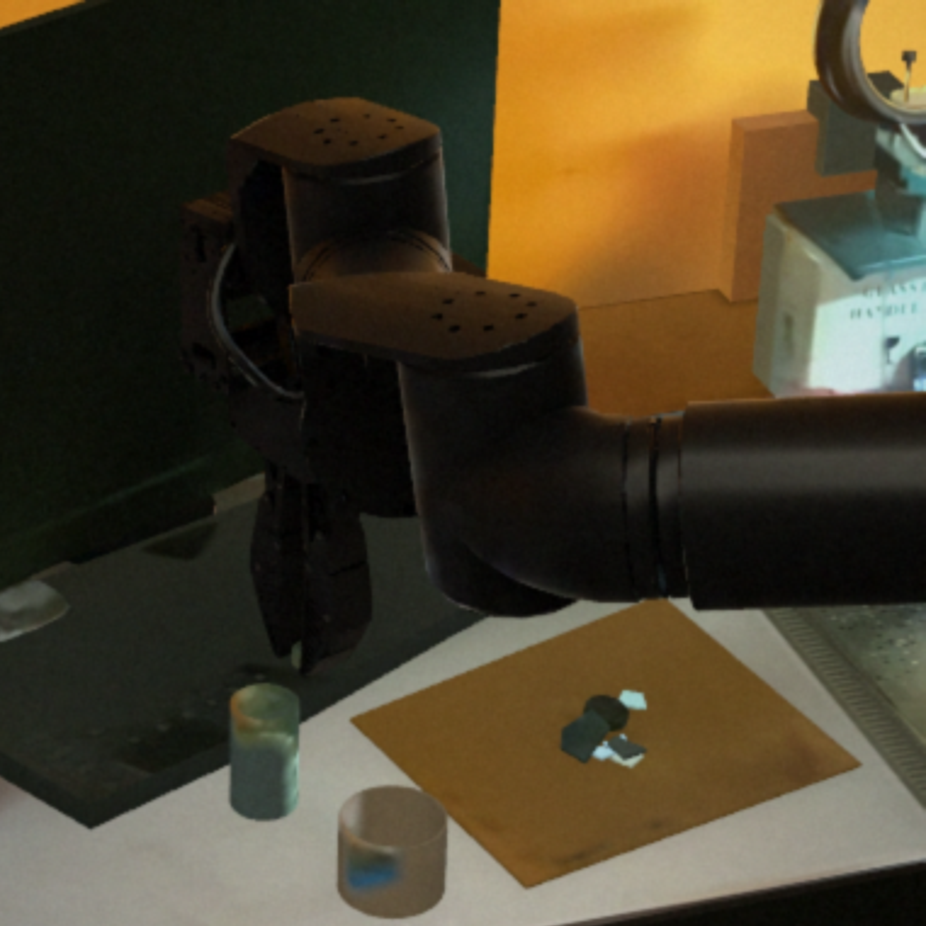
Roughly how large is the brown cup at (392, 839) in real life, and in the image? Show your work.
Actual size ≈ 7.3 cm
Edge pixels: (392, 785), (392, 918)
Apparent size = 918 - 785 = 133 px
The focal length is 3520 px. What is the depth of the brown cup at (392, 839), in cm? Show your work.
Distance = focal length × actual size / apparent size = 3520 × 7.3 / 133 = 193.2 cm
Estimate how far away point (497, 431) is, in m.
1.43
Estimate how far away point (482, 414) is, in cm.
143.0
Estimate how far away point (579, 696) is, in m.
2.04
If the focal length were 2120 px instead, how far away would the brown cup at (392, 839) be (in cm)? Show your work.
Distance = focal length × actual size / apparent size = 2120 × 7.3 / 133 = 116.4 cm
